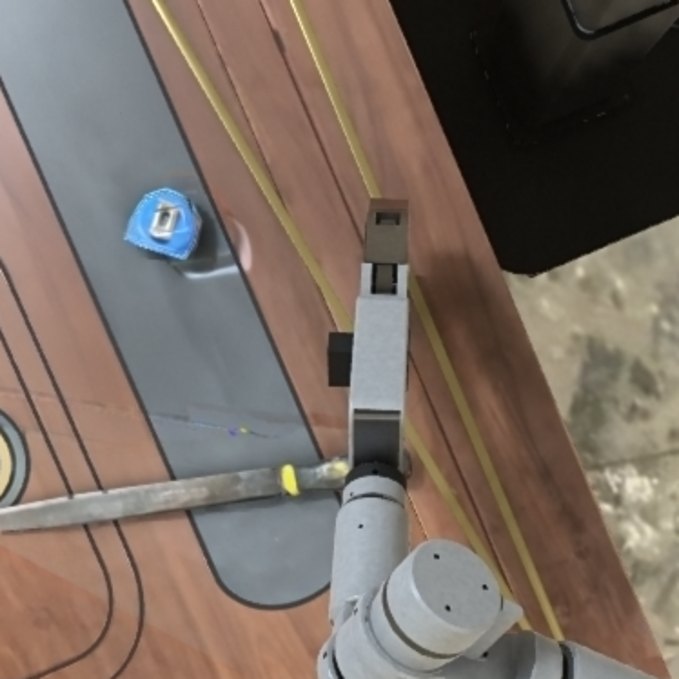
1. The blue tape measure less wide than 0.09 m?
Yes
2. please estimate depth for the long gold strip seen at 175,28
1.22 m
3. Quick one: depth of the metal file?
1.23 m
